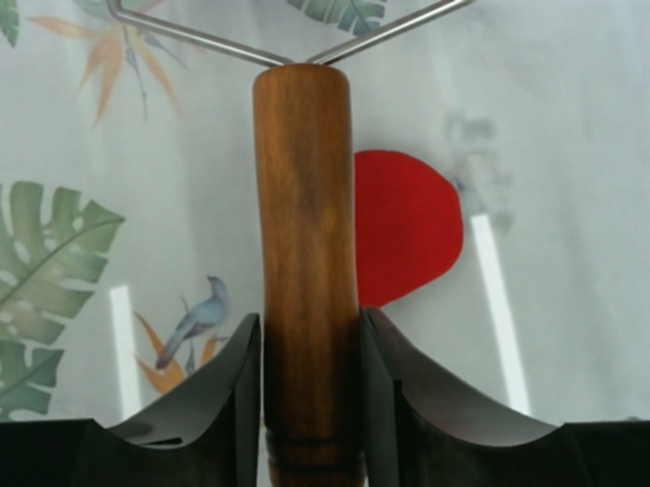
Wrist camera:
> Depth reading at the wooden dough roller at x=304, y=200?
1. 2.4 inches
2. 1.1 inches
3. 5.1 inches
3
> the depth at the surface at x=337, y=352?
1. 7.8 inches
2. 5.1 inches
2
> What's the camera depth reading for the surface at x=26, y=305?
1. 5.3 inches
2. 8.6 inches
2
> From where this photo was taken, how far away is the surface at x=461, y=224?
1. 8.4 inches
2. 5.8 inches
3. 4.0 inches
1
